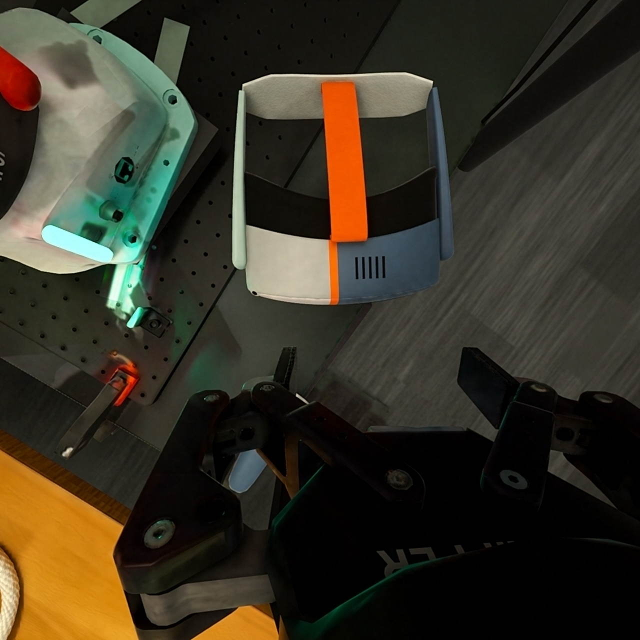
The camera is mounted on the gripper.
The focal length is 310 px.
quick q: pixel (609, 636) farther from cam than the headset at (376, 240)?
=> No.
What is the distance between the camera and pixel (270, 639), in cm?
=> 40.9 cm.
Work out whether pixel (113, 224) or pixel (180, 453) is the more distant one.
=> Pixel (113, 224).
Tell me the distance between pixel (180, 453) and the headset at (376, 240). Report lengths in cm.
=> 18.8 cm.
How far is pixel (377, 557) from me, looking through this camera, in cm?
=> 5.9 cm.
Can you tell me which is farther away, pixel (288, 461) or pixel (373, 487)?
=> Pixel (288, 461).
